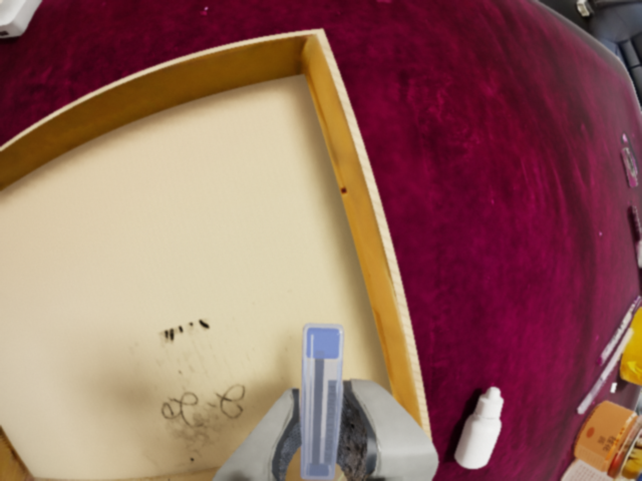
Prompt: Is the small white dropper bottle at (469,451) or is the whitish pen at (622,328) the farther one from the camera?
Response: the whitish pen

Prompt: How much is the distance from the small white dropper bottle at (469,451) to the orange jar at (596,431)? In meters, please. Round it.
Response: 0.24 m

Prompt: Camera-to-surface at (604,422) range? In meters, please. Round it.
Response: 0.18 m

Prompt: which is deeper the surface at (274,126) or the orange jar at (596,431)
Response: the orange jar at (596,431)

